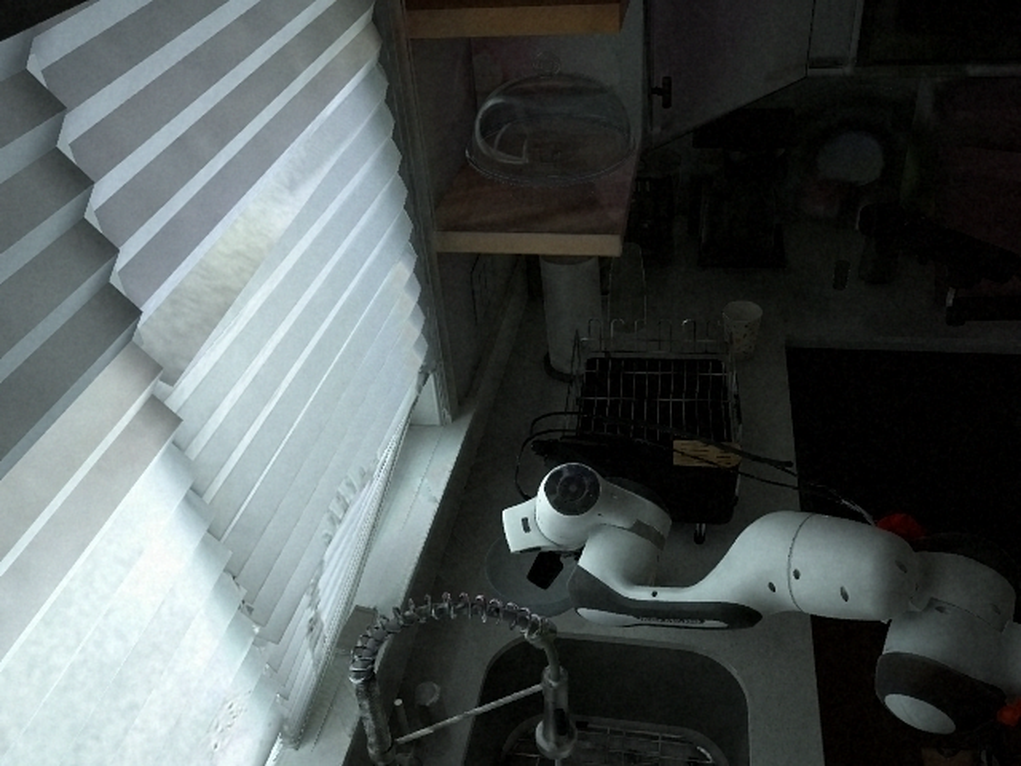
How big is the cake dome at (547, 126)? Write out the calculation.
Real span ≈ 23.3 cm
Edges: (491, 93), (612, 164)
Apparent span = √((612 - 491)² + (164 - 93)²) = 140 px
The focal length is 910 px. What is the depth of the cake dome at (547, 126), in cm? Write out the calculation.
Distance = focal length · real span / apparent span = 910 · 23.3 / 140 = 151.4 cm
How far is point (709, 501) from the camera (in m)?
1.532
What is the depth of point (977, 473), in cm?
229.1
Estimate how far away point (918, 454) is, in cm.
229.0
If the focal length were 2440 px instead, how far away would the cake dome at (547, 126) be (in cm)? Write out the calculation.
Distance = focal length · real span / apparent span = 2440 · 23.3 / 140 = 406.1 cm
